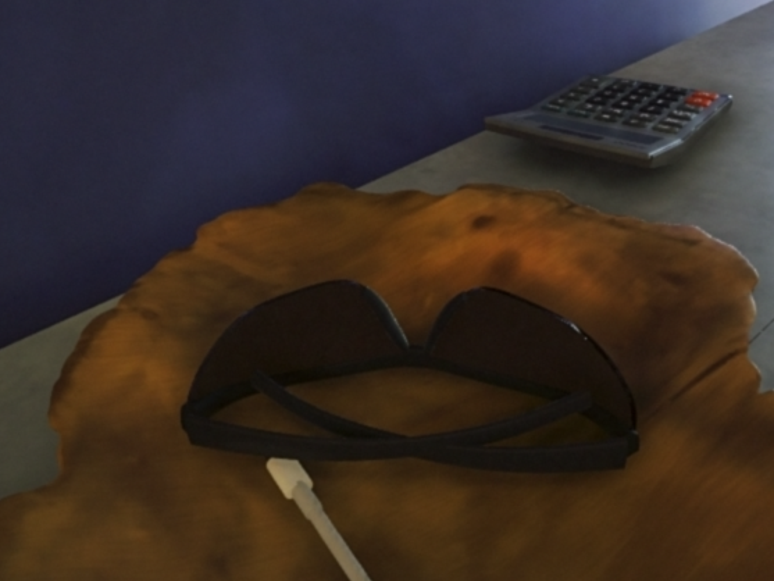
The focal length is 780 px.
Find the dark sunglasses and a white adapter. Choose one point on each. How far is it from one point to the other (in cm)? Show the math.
Dark sunglasses: at (359, 321), depth ≈ 25.7 cm
White adapter: at (300, 488), depth ≈ 22.6 cm
Difference in the image plane ≈ 4.6 cm
Depth difference = 25.7 - 22.6 = 3.1 cm
Distance = sqrt(difference in the image plane^2 + depth difference^2) = sqrt(4.6^2 + 3.1^2) = 5.5 cm
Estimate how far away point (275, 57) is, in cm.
40.6
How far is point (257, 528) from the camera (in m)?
0.221
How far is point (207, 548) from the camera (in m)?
0.211
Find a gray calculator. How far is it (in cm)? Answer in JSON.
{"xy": [592, 123], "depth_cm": 45.7}
